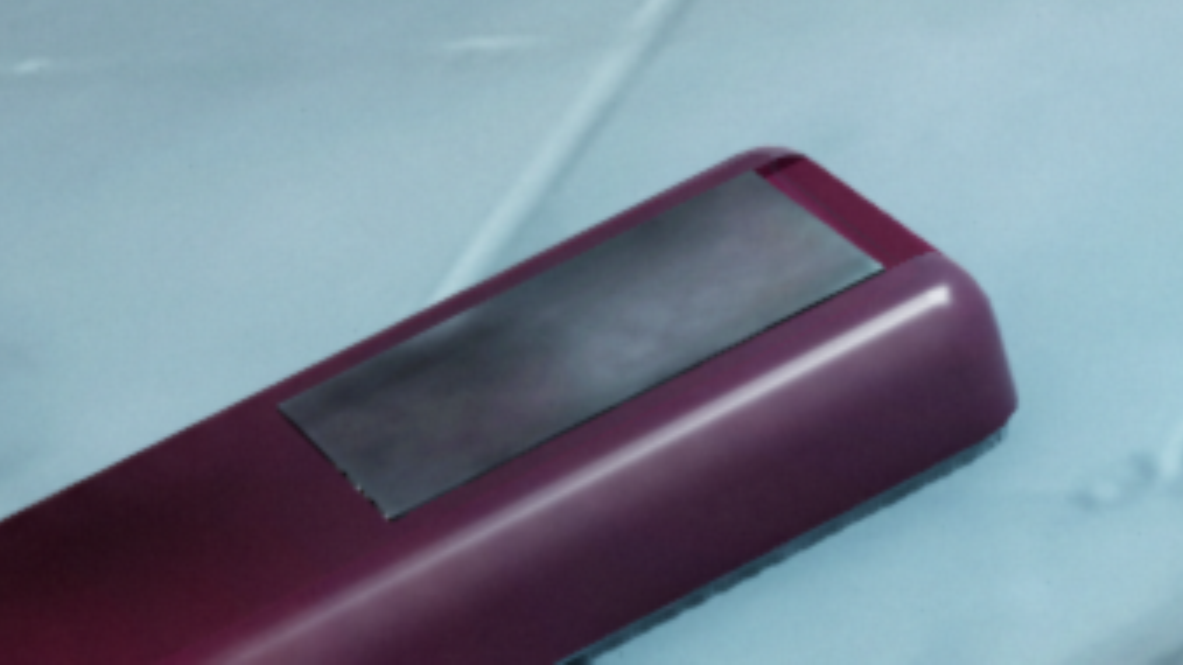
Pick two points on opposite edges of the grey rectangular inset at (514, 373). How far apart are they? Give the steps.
Physical size ≈ 5.5 cm
Opposite edges: (332, 465), (822, 220)
Apparent size = √((822 − 332)² + (465 − 220)²) = 548 px
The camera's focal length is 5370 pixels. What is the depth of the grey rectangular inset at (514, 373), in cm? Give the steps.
Depth = focal length × physical size ÷ apparent size = 5370 × 5.5 ÷ 548 = 53.9 cm
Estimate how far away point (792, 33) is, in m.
0.608
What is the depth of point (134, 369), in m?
0.583
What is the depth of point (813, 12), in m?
0.611
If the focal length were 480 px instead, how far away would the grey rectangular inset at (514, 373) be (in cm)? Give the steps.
Depth = focal length × physical size ÷ apparent size = 480 × 5.5 ÷ 548 = 4.8 cm
